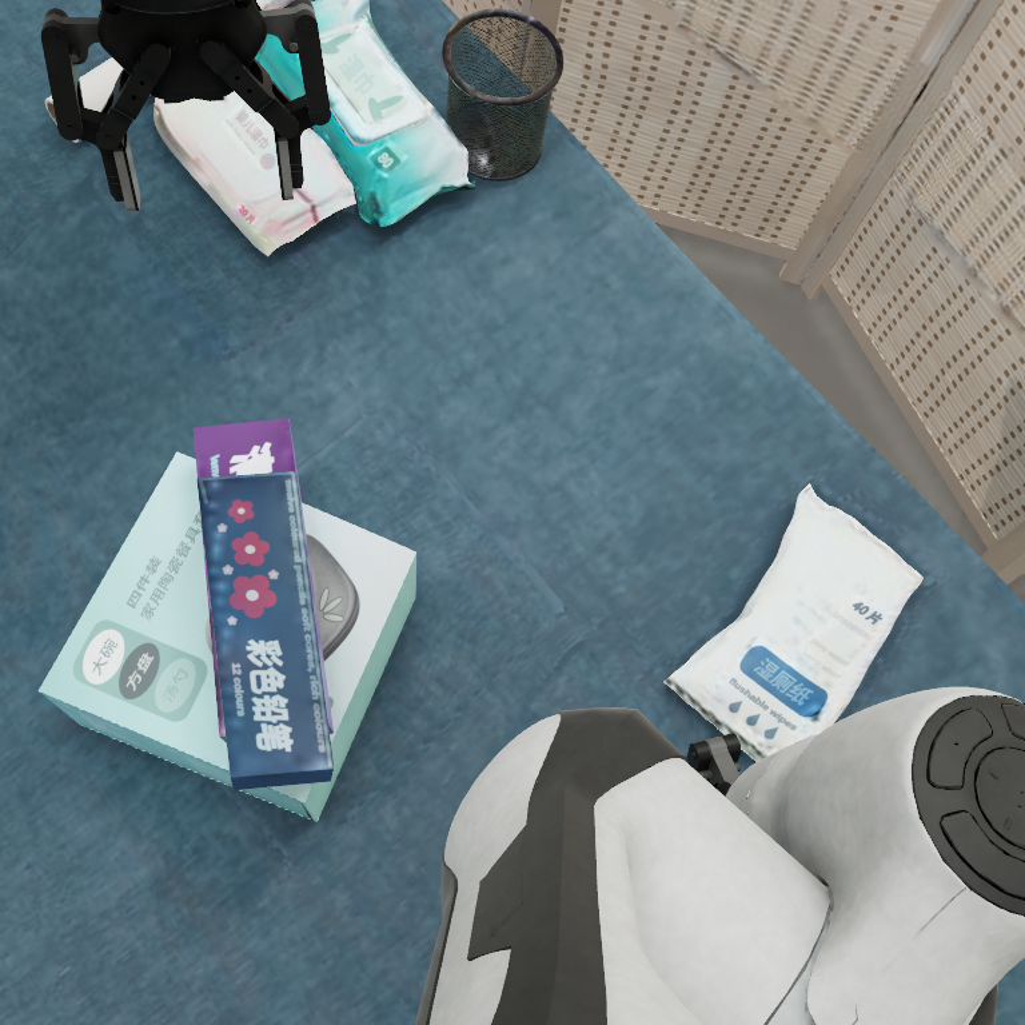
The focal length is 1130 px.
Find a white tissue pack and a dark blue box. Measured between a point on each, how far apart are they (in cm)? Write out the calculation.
White tissue pack: at (796, 673), depth ≈ 76.9 cm
Dark blue box: at (275, 569), depth ≈ 60.4 cm
Difference in the image plane ≈ 33.0 cm
Depth difference = 76.9 - 60.4 = 16.5 cm
Total distance = √(difference in the image plane² + depth difference²) = √(33.0² + 16.5²) = 36.9 cm
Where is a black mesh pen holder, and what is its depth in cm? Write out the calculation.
Pixel: (522, 70)
Edge pixels: (502, 8), (502, 181)
Size in the image = 181 - 8 = 173 px
Actual size ≈ 12.8 cm
Distance = focal length · actual size / size in the image = 1130 · 12.8 / 173 = 83.6 cm
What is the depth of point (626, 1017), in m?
0.218
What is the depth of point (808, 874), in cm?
37.9
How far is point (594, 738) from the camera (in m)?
0.367
